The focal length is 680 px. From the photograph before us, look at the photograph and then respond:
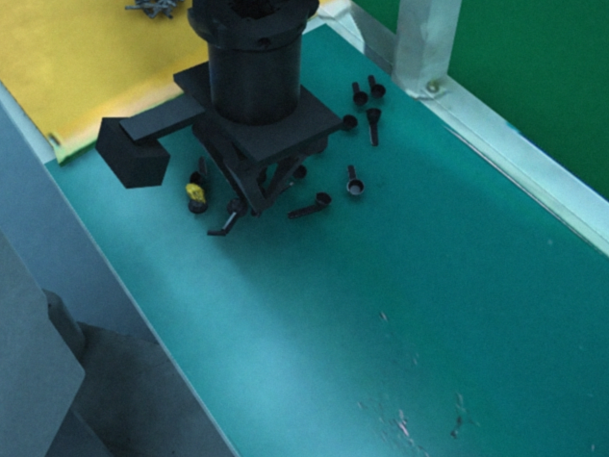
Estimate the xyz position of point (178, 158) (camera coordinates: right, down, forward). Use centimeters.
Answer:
(-10.6, -5.9, 56.9)

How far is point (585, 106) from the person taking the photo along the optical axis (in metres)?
0.595

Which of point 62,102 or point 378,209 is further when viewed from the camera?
point 62,102

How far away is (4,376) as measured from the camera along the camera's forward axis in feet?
1.686

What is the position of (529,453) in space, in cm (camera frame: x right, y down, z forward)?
(13.9, 13.9, 42.4)

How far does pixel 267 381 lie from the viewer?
454 millimetres

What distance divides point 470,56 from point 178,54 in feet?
0.893

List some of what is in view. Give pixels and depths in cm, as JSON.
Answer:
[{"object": "black earphone housing", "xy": [239, 211], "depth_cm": 50.9}]

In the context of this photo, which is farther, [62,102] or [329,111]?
[62,102]

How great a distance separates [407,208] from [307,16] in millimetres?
192

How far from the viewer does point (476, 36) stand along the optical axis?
25.64 inches

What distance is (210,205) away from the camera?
0.540 m

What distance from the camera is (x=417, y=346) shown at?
467 mm

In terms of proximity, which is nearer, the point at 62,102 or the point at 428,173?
the point at 428,173

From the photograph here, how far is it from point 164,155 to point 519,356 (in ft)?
0.880

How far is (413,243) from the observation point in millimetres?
515

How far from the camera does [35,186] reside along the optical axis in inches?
59.55

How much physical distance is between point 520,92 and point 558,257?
0.566ft
